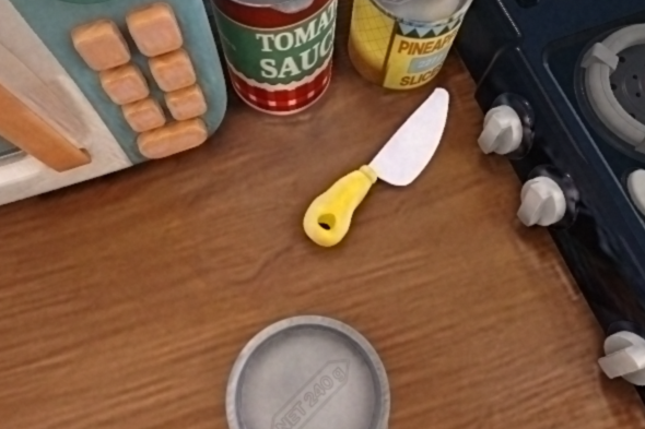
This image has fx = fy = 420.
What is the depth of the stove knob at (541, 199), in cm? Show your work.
Real size ≈ 2.7 cm
Endpoints: (541, 176), (541, 224)
Size in pixels = 224 − 176 = 48 px
Distance from the camera = focal length × real size ÷ size in pixels = 420 × 2.7 ÷ 48 = 23.6 cm
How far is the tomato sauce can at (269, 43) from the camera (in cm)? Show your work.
Real size ≈ 6.1 cm
Endpoints: (223, 49), (334, 36)
Size in pixels = √((334 − 223)² + (49 − 36)²) = 112 px
Distance from the camera = focal length × real size ÷ size in pixels = 420 × 6.1 ÷ 112 = 22.9 cm
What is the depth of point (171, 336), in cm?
23.0
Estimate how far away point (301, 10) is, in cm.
18.6
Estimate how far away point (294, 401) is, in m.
0.18
